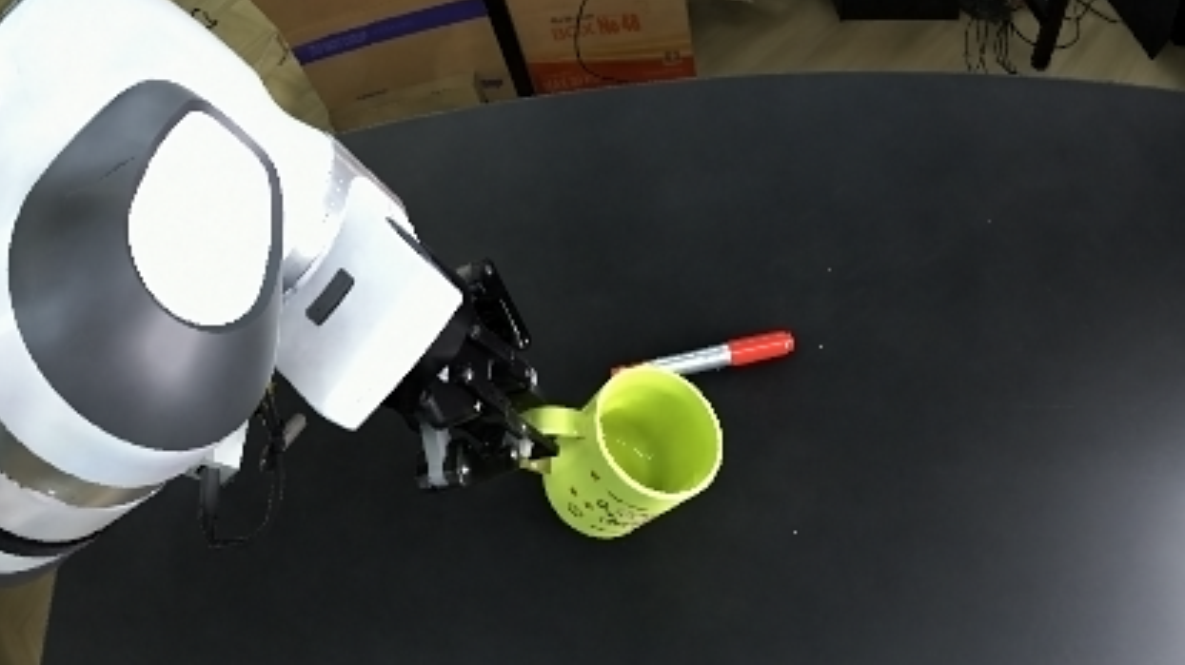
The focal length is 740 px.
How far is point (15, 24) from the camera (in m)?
0.133
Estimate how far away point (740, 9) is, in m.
1.814
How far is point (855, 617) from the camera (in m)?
0.471
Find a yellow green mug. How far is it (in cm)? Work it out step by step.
Location: (643, 415)
Edge pixels: (545, 487), (709, 405)
Size in the image = √((709 - 545)² + (487 - 405)²) = 183 px
Real size ≈ 12.1 cm
Distance from the camera = focal length × real size / size in the image = 740 × 12.1 / 183 = 48.9 cm
